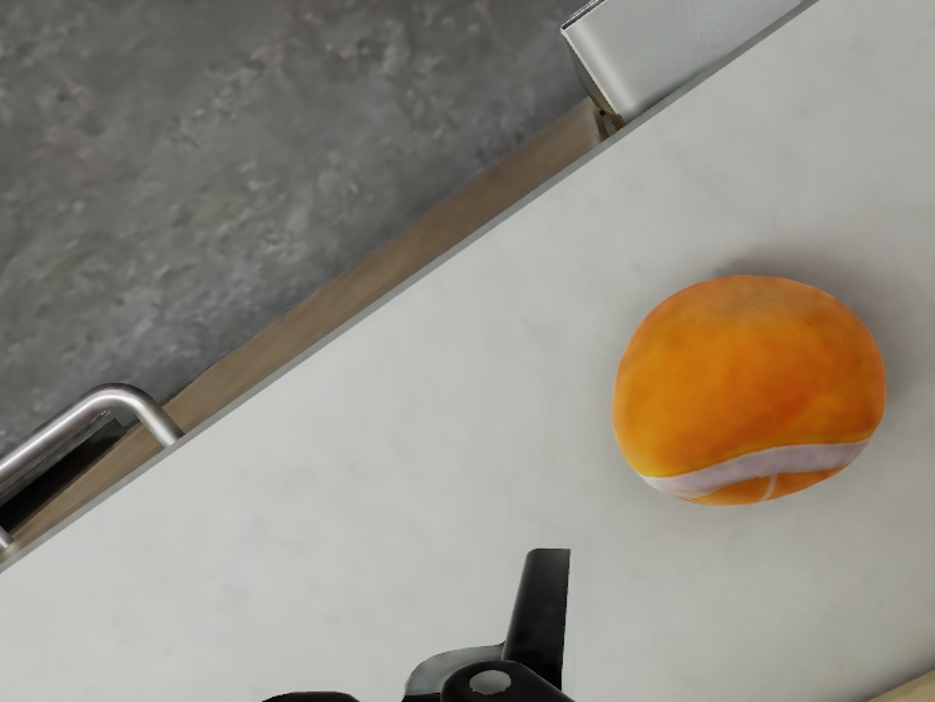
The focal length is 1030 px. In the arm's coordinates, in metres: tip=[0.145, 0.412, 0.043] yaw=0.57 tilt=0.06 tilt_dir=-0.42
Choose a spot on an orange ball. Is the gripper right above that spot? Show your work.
Orange ball: pixel (738, 357)
Where the gripper would land: (775, 495)
Gap right in the image ≈ -0.009 m
Gap up in the image ≈ 0.031 m
Image right, in the arm's axes = (cos(yaw), sin(yaw)) = (cos(0.57), sin(0.57)) = (0.842, 0.540)
Image up, in the arm's axes = (-sin(yaw), cos(yaw)) = (-0.540, 0.842)
Move = gap right × image right + gap up × image up = -0.009 × (0.842, 0.540) + 0.031 × (-0.540, 0.842) = (-0.024, 0.021) m
Target = tip + move = (0.145, 0.412) + (-0.024, 0.021) = (0.121, 0.433) m
Length of the move = √((-0.024)² + 0.021²) = 0.032 m
Lined up (within 0.02 m)? 0.032 ≥ 0.02, so no
